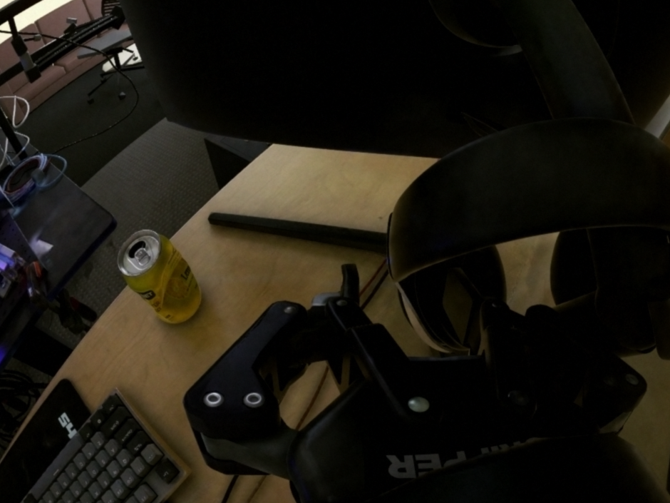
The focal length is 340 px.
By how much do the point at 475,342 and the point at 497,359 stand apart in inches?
1.75

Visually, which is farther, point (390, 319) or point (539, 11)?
point (390, 319)

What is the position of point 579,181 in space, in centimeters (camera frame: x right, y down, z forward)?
(8.2, -2.4, 9.2)

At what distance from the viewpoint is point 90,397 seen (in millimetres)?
316

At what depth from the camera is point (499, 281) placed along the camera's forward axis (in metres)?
0.254

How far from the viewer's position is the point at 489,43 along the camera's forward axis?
0.201m

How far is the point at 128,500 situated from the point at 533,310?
0.374 m

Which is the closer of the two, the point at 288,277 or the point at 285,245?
the point at 288,277

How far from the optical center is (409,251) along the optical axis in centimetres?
14.9

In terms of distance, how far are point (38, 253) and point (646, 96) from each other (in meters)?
0.950

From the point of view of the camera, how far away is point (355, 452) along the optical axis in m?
0.064

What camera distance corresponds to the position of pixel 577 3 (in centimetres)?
16.5

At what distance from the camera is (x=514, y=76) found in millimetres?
243

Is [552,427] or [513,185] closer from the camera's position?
[552,427]

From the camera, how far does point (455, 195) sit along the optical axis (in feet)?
0.408

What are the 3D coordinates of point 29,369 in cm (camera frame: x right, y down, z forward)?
(-133.7, 50.6, 99.4)

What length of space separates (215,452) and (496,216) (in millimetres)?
114
